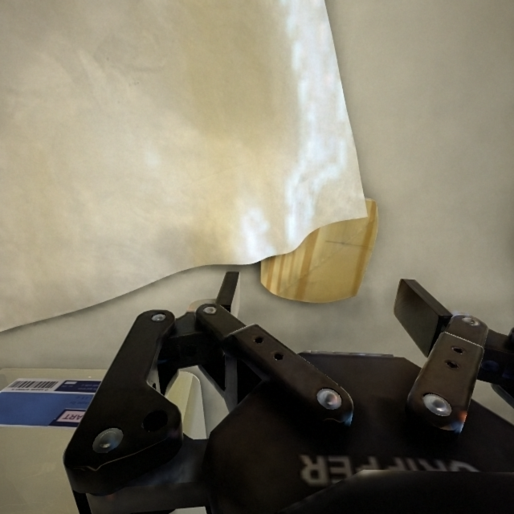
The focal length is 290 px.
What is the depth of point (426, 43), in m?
0.139
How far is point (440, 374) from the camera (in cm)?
7.8
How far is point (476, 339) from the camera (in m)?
0.100
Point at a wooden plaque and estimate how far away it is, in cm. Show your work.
Position in the image: (340, 259)
Endpoints: (278, 296), (375, 237)
Size in the image = sqrt((375 - 278)**2 + (296 - 237)**2) = 114 px
Physical size ~ 6.6 cm
Depth = focal length * physical size / size in the image = 290 * 6.6 / 114 = 16.8 cm
